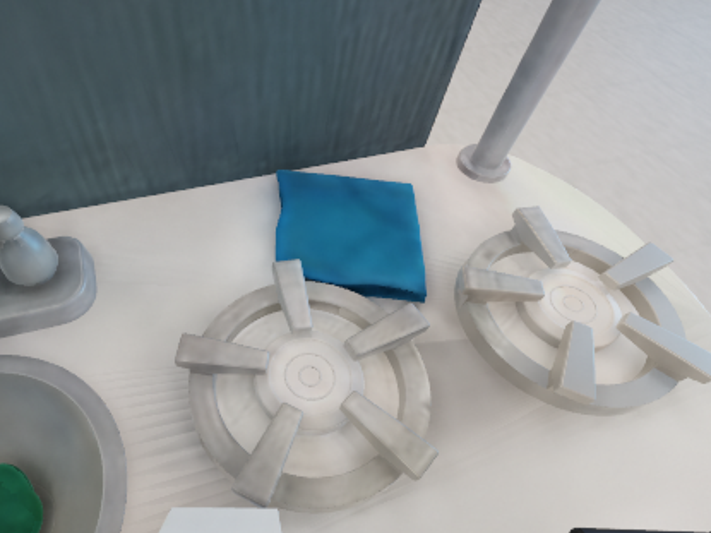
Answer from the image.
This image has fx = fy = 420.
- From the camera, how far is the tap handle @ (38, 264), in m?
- roughly 0.201 metres
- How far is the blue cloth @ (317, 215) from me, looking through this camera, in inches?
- roughly 11.9 inches
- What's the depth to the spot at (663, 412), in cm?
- roughly 27.1 centimetres
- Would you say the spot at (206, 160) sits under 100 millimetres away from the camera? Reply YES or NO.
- NO
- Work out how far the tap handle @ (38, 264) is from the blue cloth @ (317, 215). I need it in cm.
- roughly 17.8 centimetres
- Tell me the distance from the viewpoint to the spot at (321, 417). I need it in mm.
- roughly 205 millimetres
